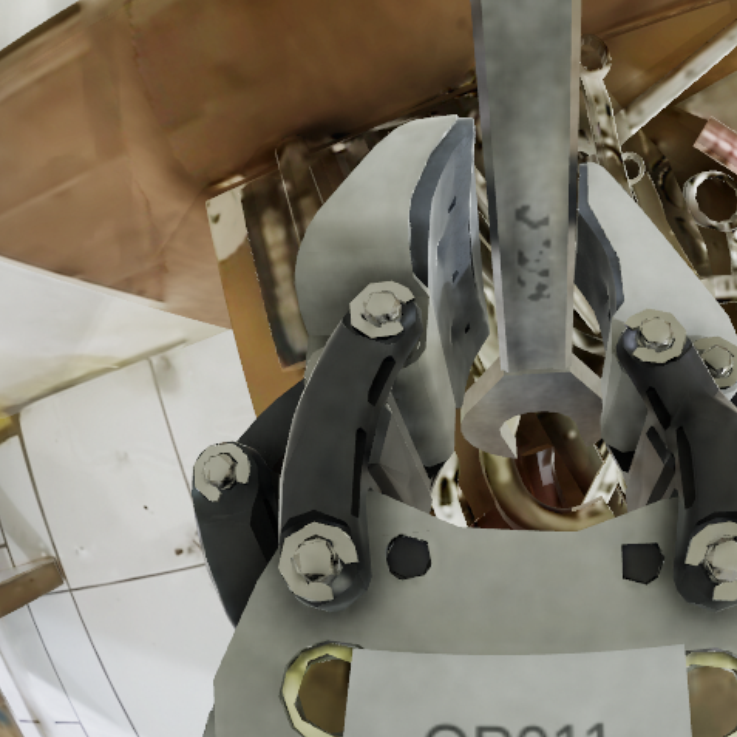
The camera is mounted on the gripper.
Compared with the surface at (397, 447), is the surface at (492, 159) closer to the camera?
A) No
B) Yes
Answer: A
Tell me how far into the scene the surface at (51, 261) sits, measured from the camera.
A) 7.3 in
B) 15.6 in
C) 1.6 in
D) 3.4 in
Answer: B
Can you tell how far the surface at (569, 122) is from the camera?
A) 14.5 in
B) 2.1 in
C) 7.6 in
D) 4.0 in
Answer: D
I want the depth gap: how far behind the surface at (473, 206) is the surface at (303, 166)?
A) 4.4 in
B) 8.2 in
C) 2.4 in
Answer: B
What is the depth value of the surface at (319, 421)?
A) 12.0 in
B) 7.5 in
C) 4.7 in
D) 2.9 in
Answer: D
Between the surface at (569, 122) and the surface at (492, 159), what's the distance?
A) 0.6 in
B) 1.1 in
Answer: A
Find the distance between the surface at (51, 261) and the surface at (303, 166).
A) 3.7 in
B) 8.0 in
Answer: B
